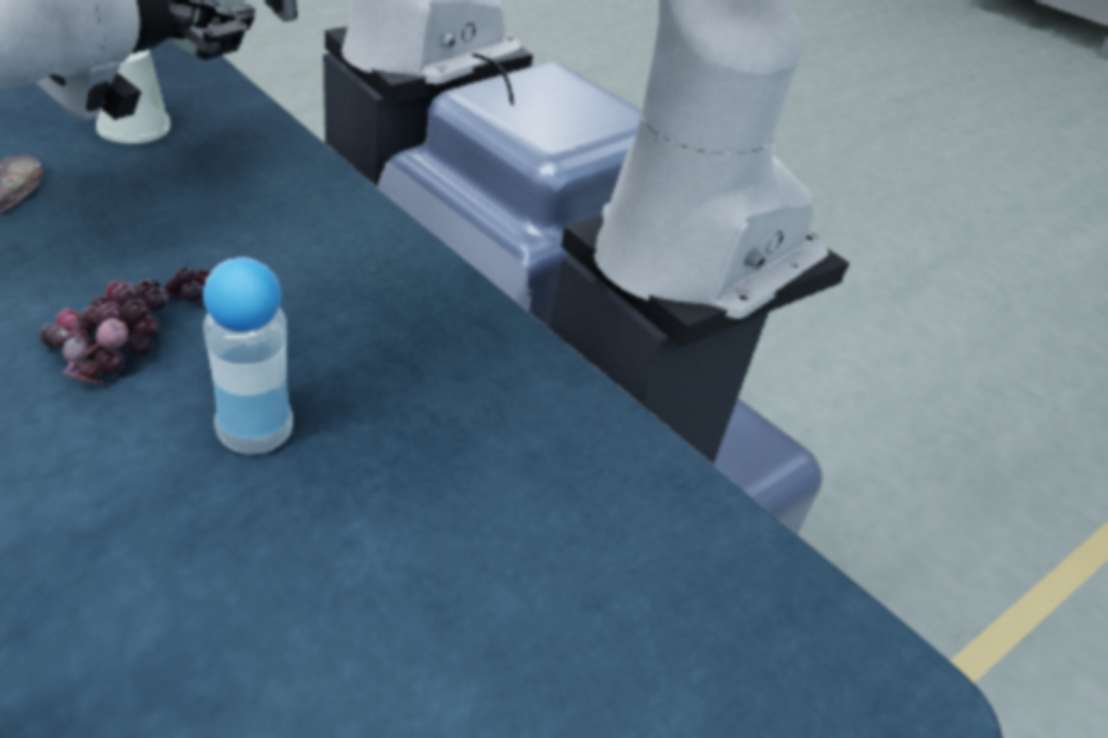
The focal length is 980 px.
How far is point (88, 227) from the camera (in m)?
0.925
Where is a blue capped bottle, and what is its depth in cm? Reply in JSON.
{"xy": [255, 388], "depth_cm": 67.7}
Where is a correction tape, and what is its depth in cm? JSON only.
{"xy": [18, 170], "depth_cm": 96.6}
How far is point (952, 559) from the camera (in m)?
1.655
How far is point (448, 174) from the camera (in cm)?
112.5
